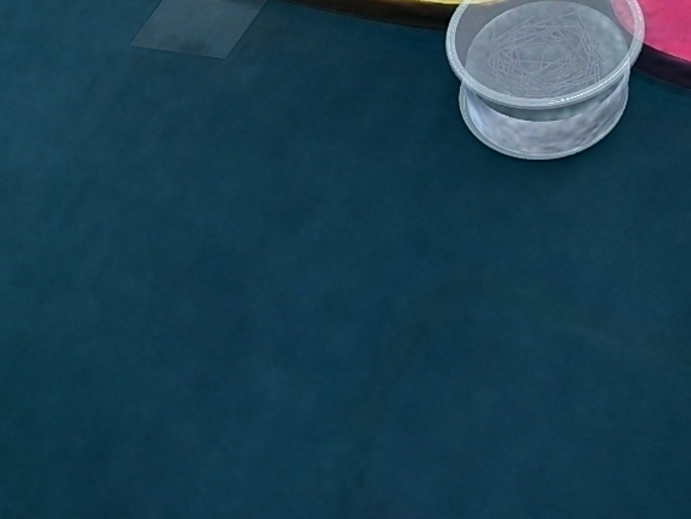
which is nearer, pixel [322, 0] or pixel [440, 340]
pixel [440, 340]
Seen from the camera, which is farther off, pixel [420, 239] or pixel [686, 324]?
pixel [420, 239]
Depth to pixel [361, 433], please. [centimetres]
18.9
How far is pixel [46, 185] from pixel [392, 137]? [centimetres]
13.8
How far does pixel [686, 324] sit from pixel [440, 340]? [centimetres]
6.6
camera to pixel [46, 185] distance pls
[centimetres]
26.0
